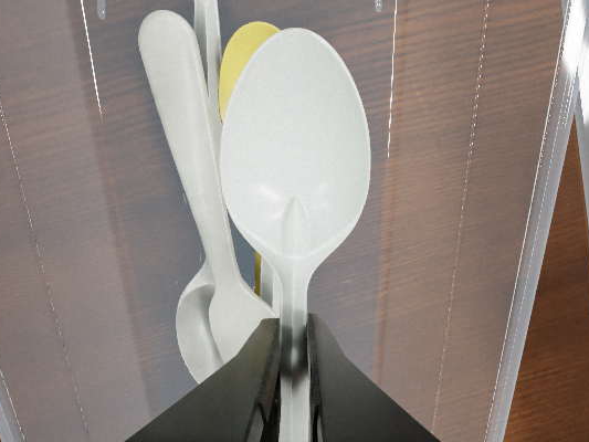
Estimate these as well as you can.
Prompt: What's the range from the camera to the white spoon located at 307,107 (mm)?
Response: 121 mm from the camera.

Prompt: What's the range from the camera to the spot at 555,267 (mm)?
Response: 245 mm from the camera.

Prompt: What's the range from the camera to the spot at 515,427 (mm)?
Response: 292 mm from the camera.

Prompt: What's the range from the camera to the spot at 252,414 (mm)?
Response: 92 mm from the camera.

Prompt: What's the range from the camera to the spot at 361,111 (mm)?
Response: 114 mm from the camera.

